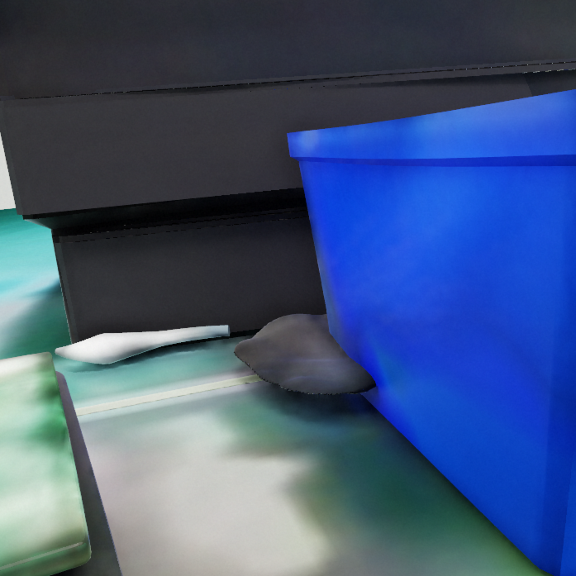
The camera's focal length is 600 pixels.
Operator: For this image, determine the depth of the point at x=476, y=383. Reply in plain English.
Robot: I'd estimate 3.7 in.
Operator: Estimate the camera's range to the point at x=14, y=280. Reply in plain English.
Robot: It's roughly 12.6 in from the lens.
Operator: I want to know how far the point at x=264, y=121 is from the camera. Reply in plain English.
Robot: Depth: 7.0 in.
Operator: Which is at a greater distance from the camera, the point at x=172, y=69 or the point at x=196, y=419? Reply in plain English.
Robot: The point at x=172, y=69, it's more distant.
